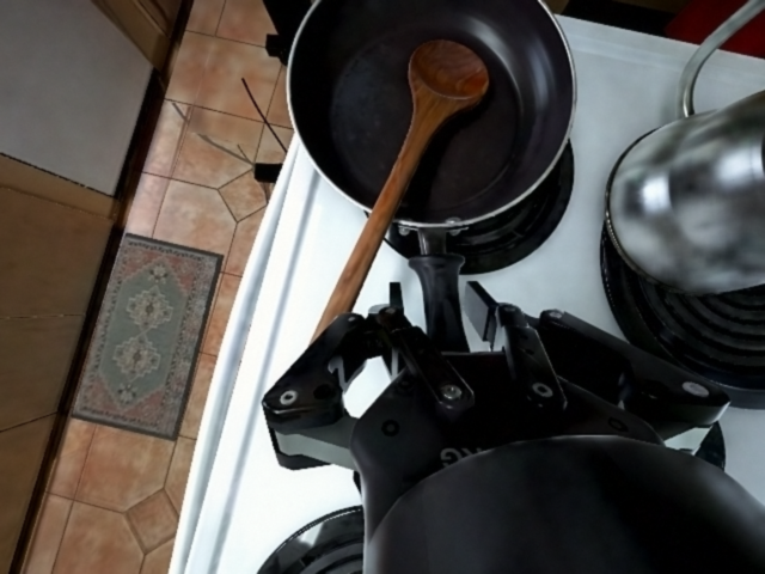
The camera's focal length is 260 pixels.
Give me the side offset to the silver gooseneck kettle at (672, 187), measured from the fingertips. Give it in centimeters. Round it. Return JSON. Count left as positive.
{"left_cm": -16}
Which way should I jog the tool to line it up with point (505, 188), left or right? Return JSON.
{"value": "right"}
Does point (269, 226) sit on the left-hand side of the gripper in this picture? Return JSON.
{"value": true}
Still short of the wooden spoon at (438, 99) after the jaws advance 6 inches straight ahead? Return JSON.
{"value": false}
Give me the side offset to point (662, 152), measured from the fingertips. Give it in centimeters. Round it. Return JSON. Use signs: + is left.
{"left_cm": -17}
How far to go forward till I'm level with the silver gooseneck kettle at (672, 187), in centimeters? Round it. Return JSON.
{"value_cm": 3}
